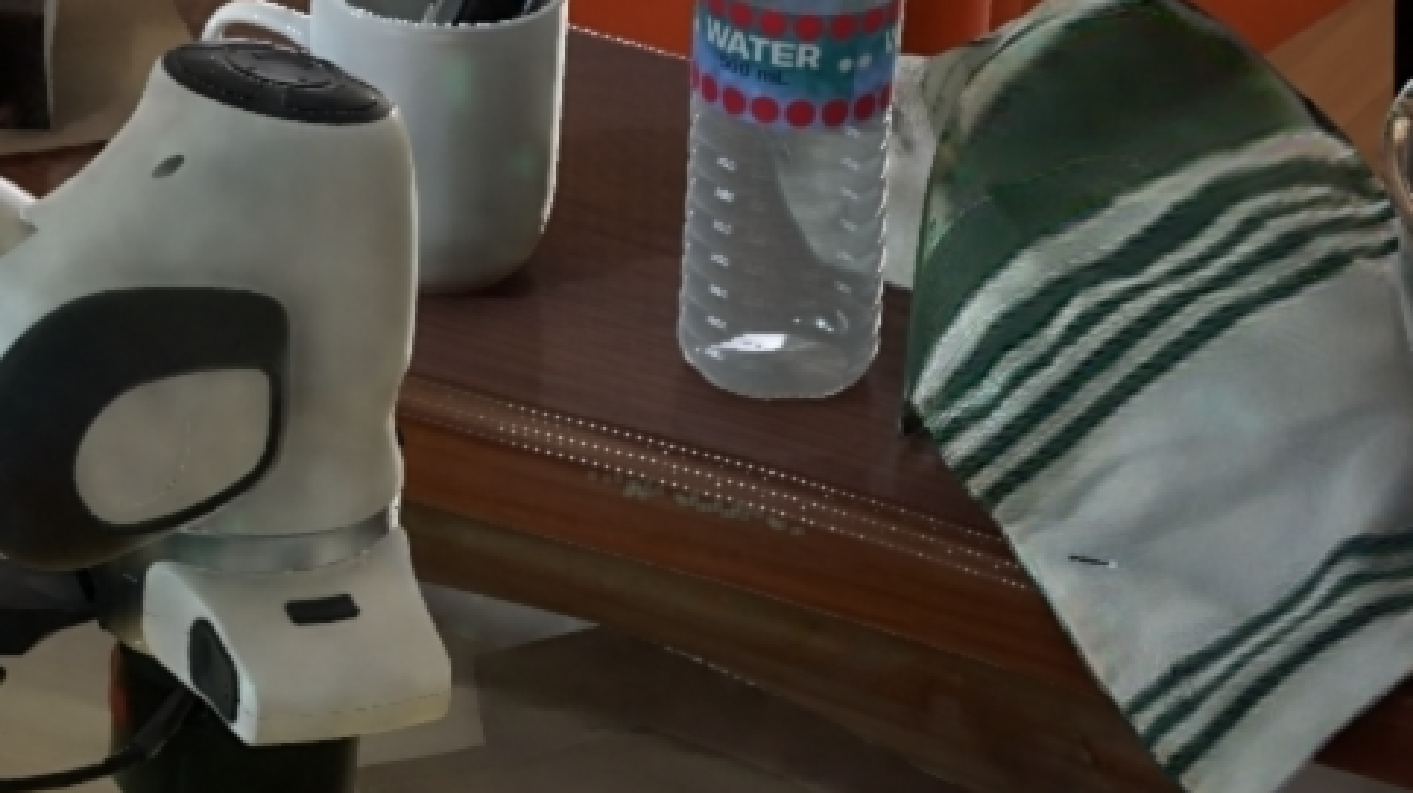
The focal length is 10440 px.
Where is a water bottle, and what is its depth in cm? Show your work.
Pixel: (805, 311)
Edges: (690, 102), (891, 118)
Apparent size = √((891 − 690)² + (118 − 102)²) = 202 px
Physical size ≈ 6.4 cm
Distance = focal length × physical size ÷ apparent size = 10440 × 6.4 ÷ 202 = 330.8 cm
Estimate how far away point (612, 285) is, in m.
3.42
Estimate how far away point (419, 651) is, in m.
3.02
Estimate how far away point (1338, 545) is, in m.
3.23
